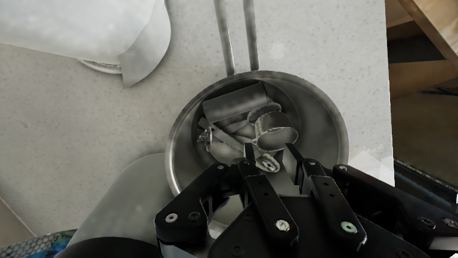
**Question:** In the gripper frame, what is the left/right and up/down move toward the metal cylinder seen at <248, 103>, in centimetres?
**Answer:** left 1.5 centimetres, up 3.8 centimetres

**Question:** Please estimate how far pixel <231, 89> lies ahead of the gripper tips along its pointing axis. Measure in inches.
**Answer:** ~3.5 inches

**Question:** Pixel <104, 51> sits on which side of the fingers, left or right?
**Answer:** left

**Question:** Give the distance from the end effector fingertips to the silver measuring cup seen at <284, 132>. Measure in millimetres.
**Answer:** ~92 millimetres

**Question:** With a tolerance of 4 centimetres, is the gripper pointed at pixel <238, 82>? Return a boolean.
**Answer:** false

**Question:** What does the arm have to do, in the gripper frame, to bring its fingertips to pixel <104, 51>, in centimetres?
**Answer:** left 15.2 centimetres, up 9.3 centimetres, forward 1.3 centimetres

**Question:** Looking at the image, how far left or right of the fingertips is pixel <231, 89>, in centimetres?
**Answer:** left 3.7 centimetres

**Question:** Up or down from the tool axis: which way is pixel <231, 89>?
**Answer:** up

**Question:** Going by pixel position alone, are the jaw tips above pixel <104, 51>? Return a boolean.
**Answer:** false

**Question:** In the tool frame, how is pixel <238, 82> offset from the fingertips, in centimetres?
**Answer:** left 2.7 centimetres, up 6.2 centimetres, forward 8.7 centimetres

